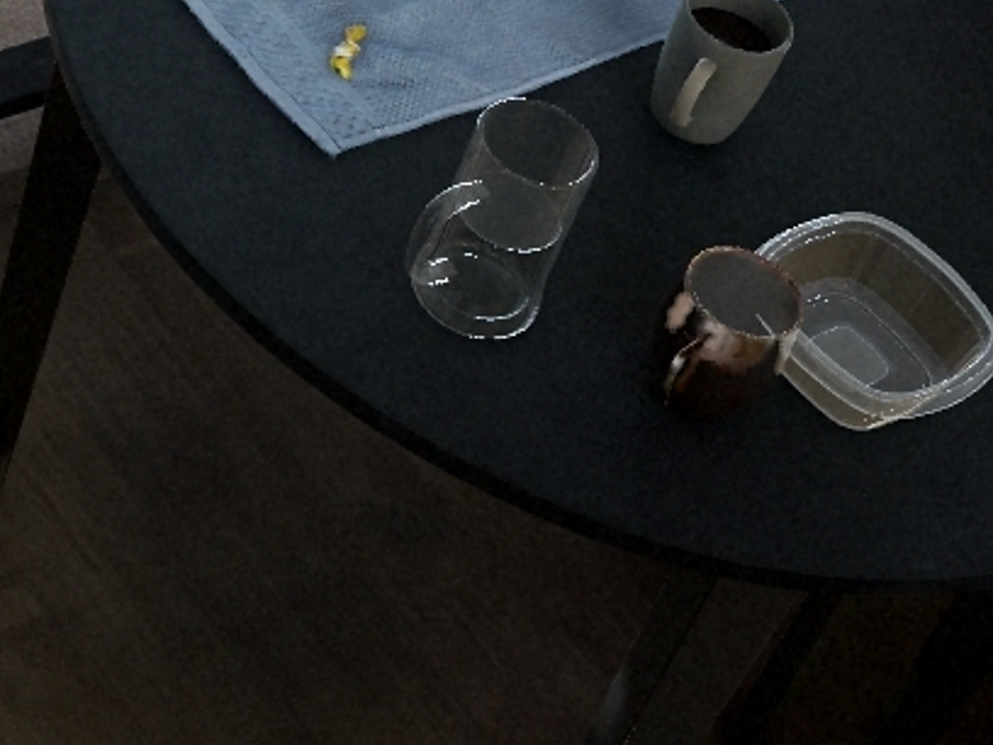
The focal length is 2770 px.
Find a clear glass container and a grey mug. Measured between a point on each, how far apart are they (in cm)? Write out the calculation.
Clear glass container: at (487, 278), depth: about 189.2 cm
Grey mug: at (709, 54), depth: about 207.7 cm
Difference across the image: about 23.5 cm
Depth difference = 207.7 - 189.2 = 18.5 cm
Total distance = sqrt(difference across the image^2 + depth difference^2) = sqrt(23.5^2 + 18.5^2) = 29.9 cm
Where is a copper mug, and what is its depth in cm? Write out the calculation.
Position in the image: (711, 366)
Edge pixels: (683, 413), (762, 255)
Size in the image = sqrt((762 - 683)^2 + (413 - 255)^2) = 177 px
True size: about 12.3 cm
Distance from the camera = focal length * true size / size in the image = 2770 * 12.3 / 177 = 192.5 cm
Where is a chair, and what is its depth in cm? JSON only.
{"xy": [814, 622], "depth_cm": 256.4}
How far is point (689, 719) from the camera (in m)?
2.052
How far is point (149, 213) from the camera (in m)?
1.934
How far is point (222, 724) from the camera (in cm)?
256.0
